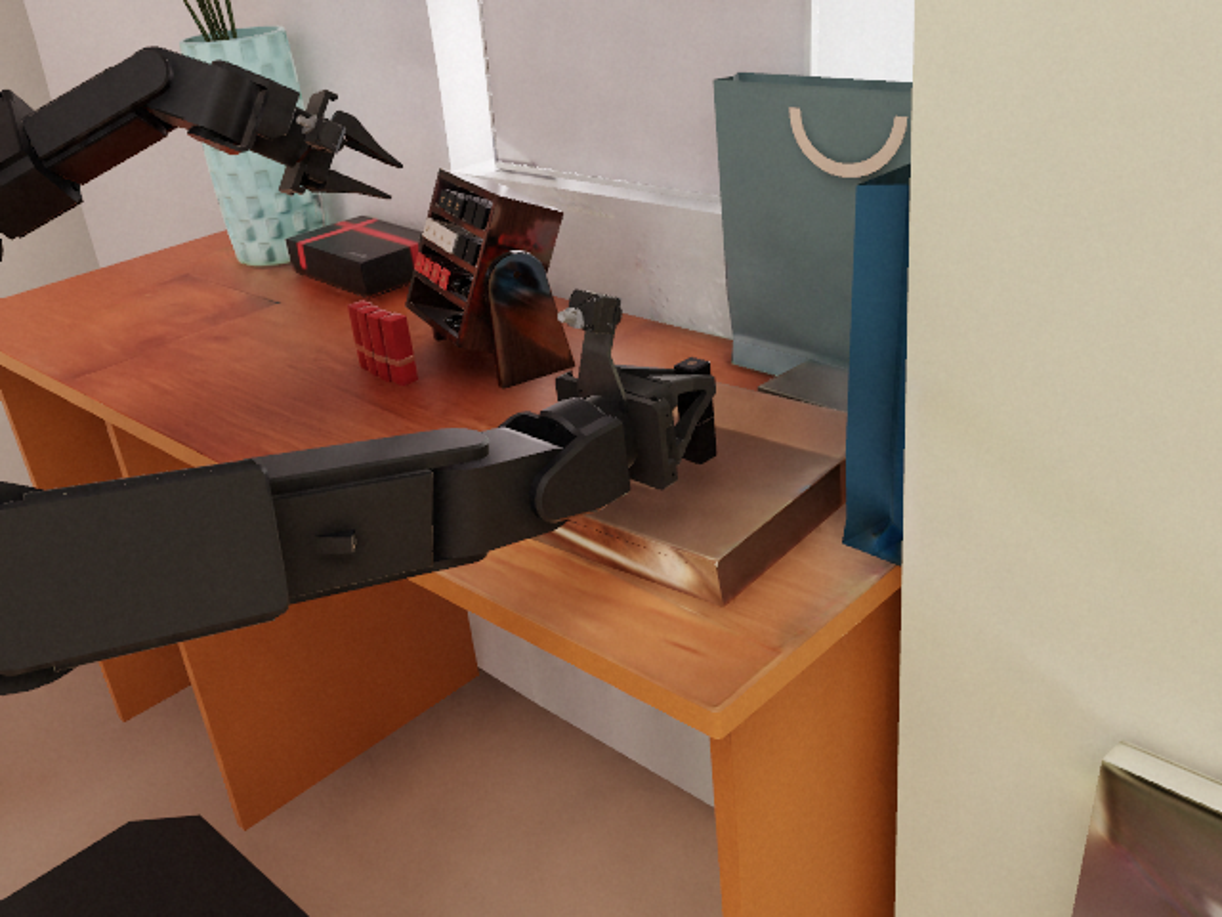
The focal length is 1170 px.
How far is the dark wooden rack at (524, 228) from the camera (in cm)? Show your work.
Real span ~ 16.7 cm
Opposite edges: (484, 351), (526, 195)
Apparent span = sqrt((526 - 484)**2 + (351 - 195)**2) = 162 px
Distance from the camera = focal length * real span / apparent span = 1170 * 16.7 / 162 = 120.6 cm
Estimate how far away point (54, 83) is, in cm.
236.4
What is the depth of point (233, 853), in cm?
134.7
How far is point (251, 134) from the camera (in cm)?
109.7
